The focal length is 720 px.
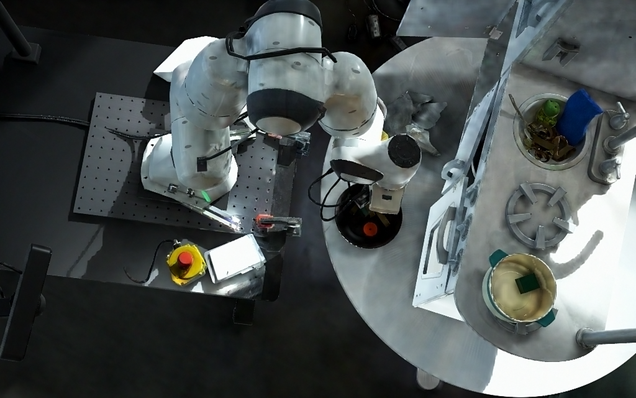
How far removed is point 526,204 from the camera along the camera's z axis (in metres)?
1.422

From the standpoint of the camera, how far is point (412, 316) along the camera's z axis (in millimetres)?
1800

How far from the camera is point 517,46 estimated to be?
1512 mm

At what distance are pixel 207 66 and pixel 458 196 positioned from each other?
674 millimetres

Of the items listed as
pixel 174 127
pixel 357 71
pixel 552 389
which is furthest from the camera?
pixel 552 389

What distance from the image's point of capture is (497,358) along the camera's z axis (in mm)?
1796

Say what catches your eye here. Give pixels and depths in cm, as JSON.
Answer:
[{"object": "white box", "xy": [218, 257], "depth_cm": 166.2}, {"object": "cream pot", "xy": [496, 280], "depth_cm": 135.0}, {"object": "stop button", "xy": [184, 263], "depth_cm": 156.3}]

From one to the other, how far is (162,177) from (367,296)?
590 mm

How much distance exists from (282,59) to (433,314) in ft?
3.184

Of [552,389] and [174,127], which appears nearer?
[174,127]

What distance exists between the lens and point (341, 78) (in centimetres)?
110.3

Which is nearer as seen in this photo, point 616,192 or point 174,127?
point 174,127

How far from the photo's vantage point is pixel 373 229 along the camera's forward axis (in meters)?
1.831

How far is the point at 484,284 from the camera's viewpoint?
1.323 meters

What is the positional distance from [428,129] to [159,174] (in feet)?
2.417

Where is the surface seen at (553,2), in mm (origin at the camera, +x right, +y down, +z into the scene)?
(439, -365, 1331)

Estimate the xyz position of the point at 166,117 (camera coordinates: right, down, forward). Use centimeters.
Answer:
(-36.9, -19.8, 173.8)

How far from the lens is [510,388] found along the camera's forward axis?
1.782 meters
